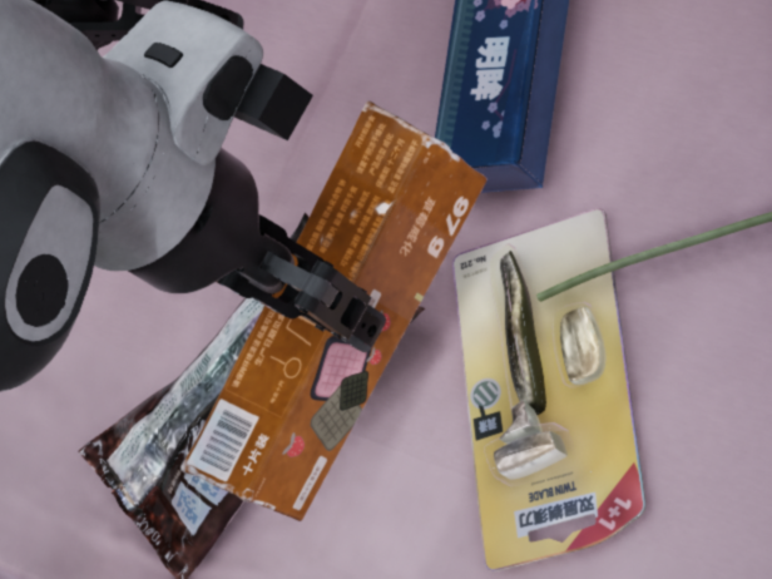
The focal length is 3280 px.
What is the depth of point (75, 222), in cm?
145.2
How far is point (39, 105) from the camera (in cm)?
144.7
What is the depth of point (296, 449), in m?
1.669
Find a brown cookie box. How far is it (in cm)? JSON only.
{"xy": [288, 366], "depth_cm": 166.8}
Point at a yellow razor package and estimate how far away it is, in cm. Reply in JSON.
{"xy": [552, 436], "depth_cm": 171.3}
